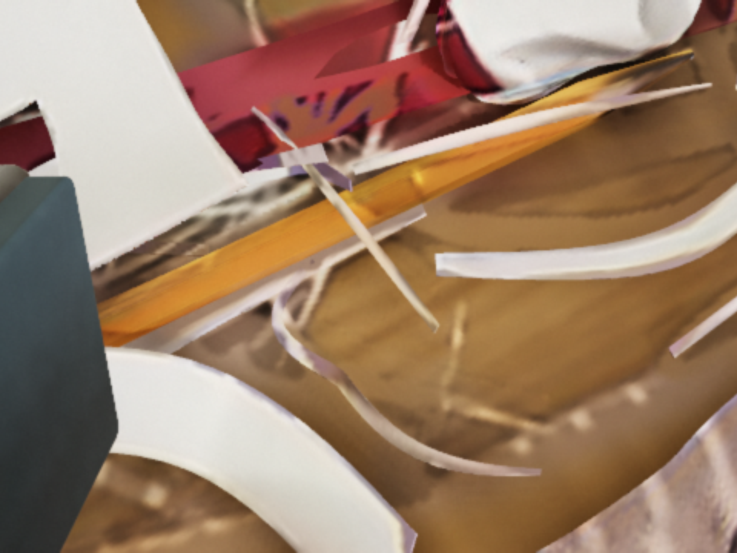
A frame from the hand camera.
- Tell me whether the orange strip located at (x=244, y=260) sits left of the fingers. Write 1 for yes and 0 for no.
- 1
- Fingertips: closer than 10 centimetres to the slotted white paper located at (x=128, y=146)? Write 1 for yes and 0 for no.
- 1
- Measured only along the gripper's pointing direction, how far away from the fingertips is the orange strip located at (x=244, y=260)? (Unit: centimeters) Answer in a sentence.
- The forward offset of the orange strip located at (x=244, y=260) from the gripper's fingertips along the gripper's pointing direction is 8.1 centimetres.
- How much left-right adjustment before the fingers are lined up with the bent white strip located at (x=605, y=257)? (Unit: centimeters) Answer in a sentence.
- In the left-right direction, the bent white strip located at (x=605, y=257) is displaced from the claw by 2.1 centimetres right.
